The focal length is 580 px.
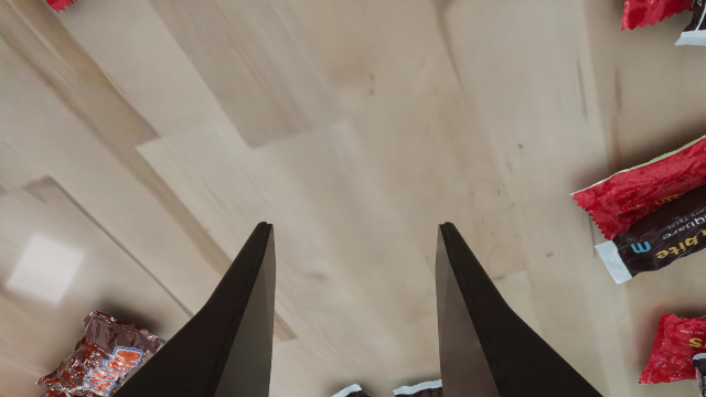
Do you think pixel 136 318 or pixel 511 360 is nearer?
pixel 511 360

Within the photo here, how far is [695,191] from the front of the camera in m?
0.225

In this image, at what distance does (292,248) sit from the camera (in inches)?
11.31

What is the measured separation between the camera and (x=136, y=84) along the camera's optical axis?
22.3 centimetres

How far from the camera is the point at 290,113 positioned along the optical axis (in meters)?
0.231

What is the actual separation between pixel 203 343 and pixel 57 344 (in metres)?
0.319

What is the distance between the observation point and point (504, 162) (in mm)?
247

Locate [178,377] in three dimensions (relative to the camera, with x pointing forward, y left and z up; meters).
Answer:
(0.077, 0.023, -0.024)

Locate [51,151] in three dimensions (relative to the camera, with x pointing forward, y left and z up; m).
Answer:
(0.247, 0.129, 0.020)

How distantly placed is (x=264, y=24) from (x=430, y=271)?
0.153m

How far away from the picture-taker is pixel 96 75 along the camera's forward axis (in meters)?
0.221

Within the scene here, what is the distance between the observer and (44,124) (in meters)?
0.237

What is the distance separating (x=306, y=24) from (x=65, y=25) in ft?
0.282

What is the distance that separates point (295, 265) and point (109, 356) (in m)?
0.123

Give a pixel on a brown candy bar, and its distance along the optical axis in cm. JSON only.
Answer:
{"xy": [104, 354], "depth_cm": 32.3}

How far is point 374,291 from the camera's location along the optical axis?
1.017 ft

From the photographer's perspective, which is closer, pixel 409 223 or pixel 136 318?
pixel 409 223

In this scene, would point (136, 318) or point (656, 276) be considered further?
point (136, 318)
